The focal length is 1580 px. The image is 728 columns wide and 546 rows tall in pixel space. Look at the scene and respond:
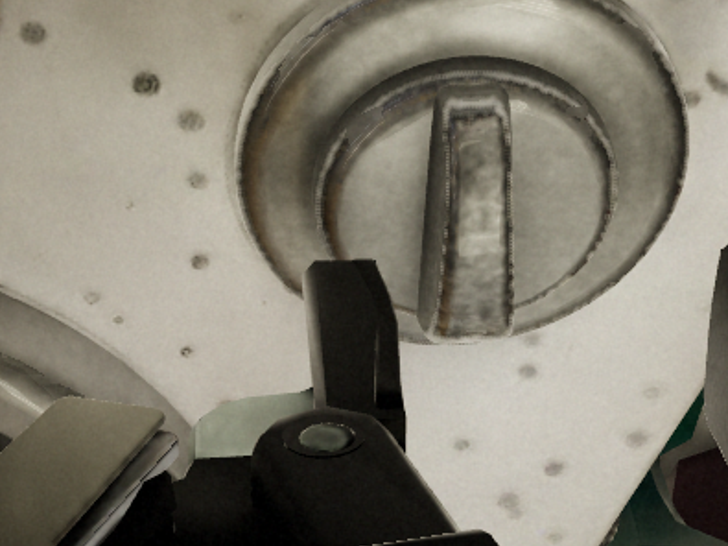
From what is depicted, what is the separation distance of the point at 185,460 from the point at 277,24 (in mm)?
65

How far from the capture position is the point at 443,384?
214mm

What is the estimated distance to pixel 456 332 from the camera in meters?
0.182

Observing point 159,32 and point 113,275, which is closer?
point 159,32

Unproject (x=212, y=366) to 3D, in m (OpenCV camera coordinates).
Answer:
(-0.020, 0.012, 0.209)

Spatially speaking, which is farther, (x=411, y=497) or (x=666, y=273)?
(x=666, y=273)

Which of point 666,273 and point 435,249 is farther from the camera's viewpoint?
point 666,273

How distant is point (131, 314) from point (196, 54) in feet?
0.131

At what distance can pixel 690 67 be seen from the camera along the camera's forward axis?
0.185m

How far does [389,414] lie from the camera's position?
13.6cm

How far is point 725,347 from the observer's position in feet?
0.554

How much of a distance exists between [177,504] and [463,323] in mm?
61

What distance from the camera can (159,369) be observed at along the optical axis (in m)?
0.209

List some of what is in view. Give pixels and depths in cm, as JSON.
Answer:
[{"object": "stove knob", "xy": [461, 146], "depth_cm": 16.8}]

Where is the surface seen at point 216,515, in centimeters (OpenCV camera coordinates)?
(-1.2, 1.9, 12.6)

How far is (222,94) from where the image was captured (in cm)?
18.3

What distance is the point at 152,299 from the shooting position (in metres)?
0.201

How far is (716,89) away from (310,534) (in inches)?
3.74
